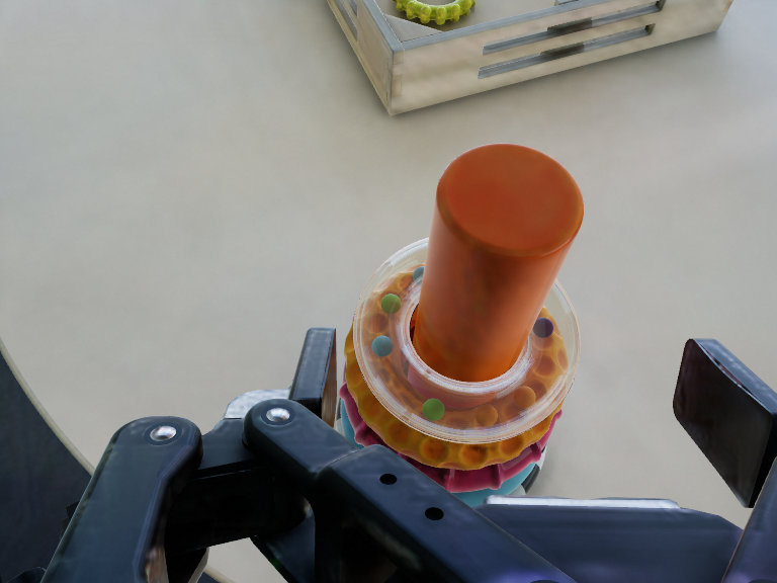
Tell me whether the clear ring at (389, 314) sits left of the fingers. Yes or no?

Yes.

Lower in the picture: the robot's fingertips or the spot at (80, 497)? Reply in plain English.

In the picture, the spot at (80, 497) appears lower than the robot's fingertips.

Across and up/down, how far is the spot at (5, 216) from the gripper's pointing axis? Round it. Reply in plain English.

Aligning the claw with the spot at (5, 216) in the gripper's frame takes 27 centimeters left and 3 centimeters down.

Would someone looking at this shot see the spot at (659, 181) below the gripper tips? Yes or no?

No.

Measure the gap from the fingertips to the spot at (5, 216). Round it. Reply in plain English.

Distance from the claw tips to the spot at (5, 216) is estimated at 35 centimeters.

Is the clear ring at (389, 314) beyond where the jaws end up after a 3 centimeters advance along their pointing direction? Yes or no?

Yes.

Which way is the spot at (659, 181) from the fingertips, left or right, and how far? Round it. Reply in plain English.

The lateral shift required before the jaws line up with the spot at (659, 181) is 15 centimeters right.

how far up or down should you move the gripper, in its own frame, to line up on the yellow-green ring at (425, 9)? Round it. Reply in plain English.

The up/down offset of the yellow-green ring at (425, 9) from the tool axis, in the end effector's frame, is 9 centimeters up.

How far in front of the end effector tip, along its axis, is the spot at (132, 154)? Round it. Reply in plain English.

For the fingertips to be even with the spot at (132, 154), the arm must advance 28 centimeters.

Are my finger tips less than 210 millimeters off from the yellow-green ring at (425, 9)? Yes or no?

No.

